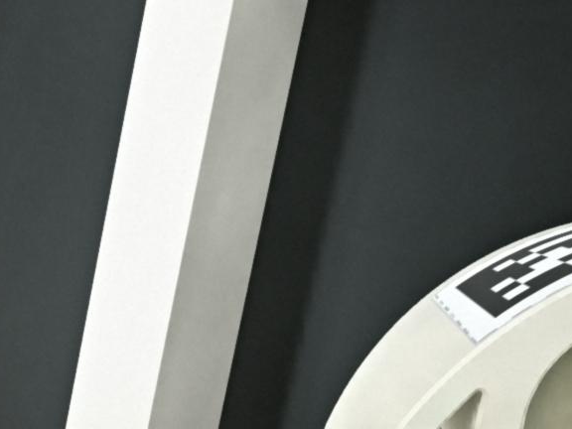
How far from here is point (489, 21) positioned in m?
0.13

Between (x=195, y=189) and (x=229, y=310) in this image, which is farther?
(x=229, y=310)

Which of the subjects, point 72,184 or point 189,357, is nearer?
point 189,357

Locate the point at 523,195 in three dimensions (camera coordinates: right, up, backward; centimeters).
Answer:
(4.6, 0.4, -13.0)

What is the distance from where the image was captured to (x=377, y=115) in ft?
0.47

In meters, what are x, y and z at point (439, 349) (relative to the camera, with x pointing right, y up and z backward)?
(0.016, -0.014, -0.070)

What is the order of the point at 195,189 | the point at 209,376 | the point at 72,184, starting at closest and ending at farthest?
the point at 195,189, the point at 209,376, the point at 72,184

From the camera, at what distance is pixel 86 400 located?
0.14 meters

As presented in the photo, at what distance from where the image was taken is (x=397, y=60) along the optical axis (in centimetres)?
14.1

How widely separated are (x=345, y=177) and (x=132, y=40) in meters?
0.07

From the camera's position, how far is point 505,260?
8.2cm

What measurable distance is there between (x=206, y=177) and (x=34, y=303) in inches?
3.26

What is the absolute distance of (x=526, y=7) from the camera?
0.13 m

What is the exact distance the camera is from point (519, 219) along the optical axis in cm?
13.0

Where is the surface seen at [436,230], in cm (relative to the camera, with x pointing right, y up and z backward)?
(3.1, -0.3, -13.7)

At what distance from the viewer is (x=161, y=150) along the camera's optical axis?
0.434 feet

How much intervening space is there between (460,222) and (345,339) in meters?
0.04

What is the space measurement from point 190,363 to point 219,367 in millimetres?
13

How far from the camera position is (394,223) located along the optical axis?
14.1cm

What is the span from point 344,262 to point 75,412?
2.51 inches

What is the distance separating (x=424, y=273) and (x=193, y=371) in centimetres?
5.3

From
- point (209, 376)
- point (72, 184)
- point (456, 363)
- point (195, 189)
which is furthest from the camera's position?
point (72, 184)
